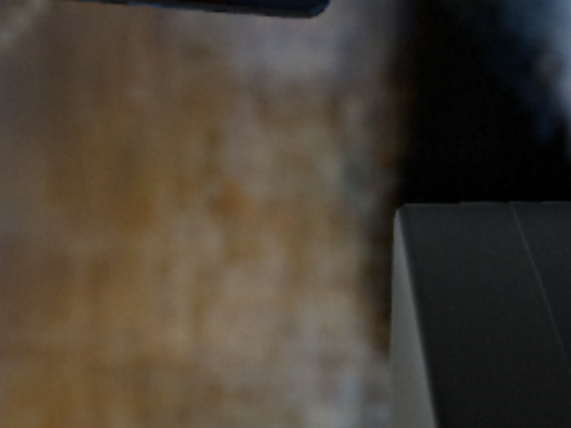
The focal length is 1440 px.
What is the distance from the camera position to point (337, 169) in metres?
0.084

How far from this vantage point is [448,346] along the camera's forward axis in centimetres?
6.9

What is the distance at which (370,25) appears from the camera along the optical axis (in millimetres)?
77

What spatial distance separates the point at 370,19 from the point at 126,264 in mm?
23

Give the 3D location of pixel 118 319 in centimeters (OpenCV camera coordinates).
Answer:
(-1.1, 0.7, 9.2)

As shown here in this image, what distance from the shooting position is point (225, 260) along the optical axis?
89 millimetres

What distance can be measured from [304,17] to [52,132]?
0.053ft

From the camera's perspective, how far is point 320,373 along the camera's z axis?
9.6cm

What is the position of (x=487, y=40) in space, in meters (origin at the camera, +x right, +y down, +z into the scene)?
(0.011, -0.009, 0.078)

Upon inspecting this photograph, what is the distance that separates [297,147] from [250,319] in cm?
1.5

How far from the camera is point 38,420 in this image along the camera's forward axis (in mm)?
99

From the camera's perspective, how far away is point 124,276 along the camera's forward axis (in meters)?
0.090

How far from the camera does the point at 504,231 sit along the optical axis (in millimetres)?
81

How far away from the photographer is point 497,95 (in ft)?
0.264

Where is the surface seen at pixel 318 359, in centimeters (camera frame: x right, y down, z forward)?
(0.2, 1.0, 9.5)
